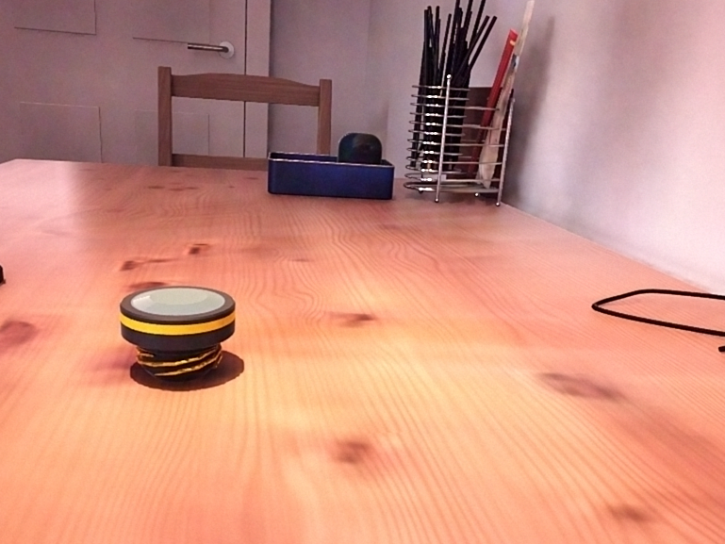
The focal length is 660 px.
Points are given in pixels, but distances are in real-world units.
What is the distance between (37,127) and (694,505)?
2140 mm

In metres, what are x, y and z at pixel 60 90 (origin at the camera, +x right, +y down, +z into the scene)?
(-0.892, -0.534, 1.998)

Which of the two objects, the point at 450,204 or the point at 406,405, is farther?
the point at 450,204

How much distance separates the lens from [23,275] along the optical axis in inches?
17.96

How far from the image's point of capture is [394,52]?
177.2cm

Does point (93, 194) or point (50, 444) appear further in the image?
point (93, 194)

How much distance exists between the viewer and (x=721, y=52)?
0.582 metres

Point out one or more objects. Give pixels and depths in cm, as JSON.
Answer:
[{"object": "round black toy", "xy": [177, 346], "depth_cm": 29.0}, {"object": "long beige strip", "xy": [497, 122], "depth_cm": 89.3}, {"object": "silver wire utensil holder", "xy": [463, 188], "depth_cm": 94.0}, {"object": "chair", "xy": [209, 87], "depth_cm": 159.2}, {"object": "black chopsticks", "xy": [460, 39], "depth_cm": 88.7}, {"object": "dark blue box", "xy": [322, 168], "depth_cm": 88.3}]

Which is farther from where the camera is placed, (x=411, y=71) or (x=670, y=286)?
(x=411, y=71)

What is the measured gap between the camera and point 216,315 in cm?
29.7

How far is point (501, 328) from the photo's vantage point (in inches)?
16.27

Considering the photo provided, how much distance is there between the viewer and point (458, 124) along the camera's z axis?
3.029 ft

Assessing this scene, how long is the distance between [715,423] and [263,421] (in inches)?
8.09

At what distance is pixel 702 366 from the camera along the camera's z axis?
37.2 cm

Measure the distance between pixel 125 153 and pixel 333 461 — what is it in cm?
201.1

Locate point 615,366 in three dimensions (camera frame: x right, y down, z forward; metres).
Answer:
(0.140, 0.052, 0.363)

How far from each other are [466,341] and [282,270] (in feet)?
0.602

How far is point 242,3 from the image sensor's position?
2027 millimetres
